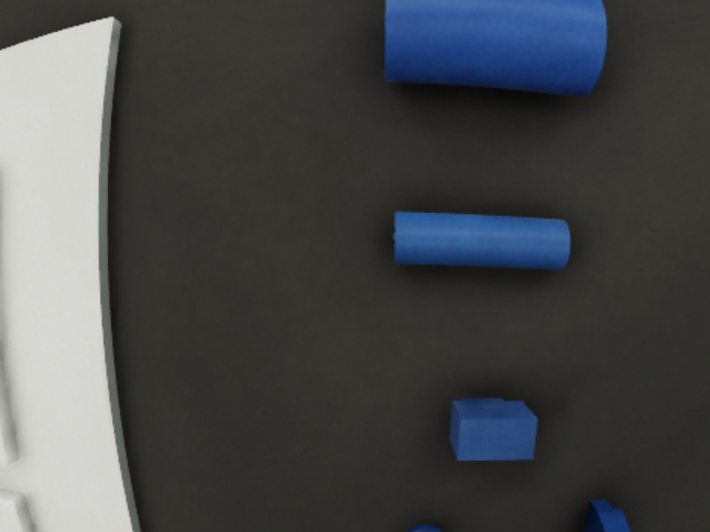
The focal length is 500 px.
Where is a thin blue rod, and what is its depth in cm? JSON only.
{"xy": [511, 245], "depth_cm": 13.2}
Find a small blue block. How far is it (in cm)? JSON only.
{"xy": [604, 526], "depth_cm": 14.4}
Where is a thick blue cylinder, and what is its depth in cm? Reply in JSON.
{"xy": [472, 20], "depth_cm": 10.6}
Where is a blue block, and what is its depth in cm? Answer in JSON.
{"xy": [482, 424], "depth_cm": 12.8}
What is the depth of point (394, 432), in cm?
15.6
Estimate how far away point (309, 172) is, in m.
0.144
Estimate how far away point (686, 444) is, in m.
0.158
